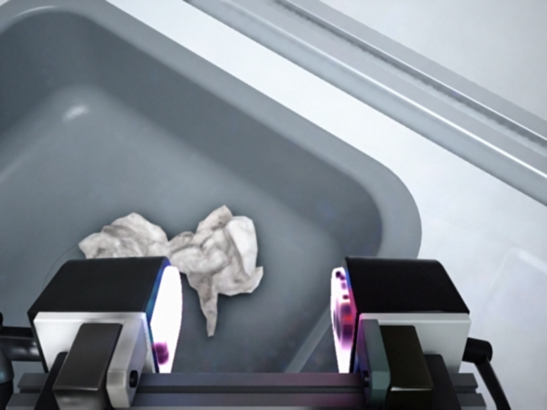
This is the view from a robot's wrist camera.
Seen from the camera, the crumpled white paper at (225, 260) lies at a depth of 26 centimetres.
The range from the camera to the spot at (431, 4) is 31 centimetres.
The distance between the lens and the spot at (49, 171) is 30 centimetres.
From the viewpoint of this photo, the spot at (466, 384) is 11 centimetres away.
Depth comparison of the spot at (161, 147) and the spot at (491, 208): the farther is the spot at (161, 147).
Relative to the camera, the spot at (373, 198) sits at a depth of 23 centimetres.
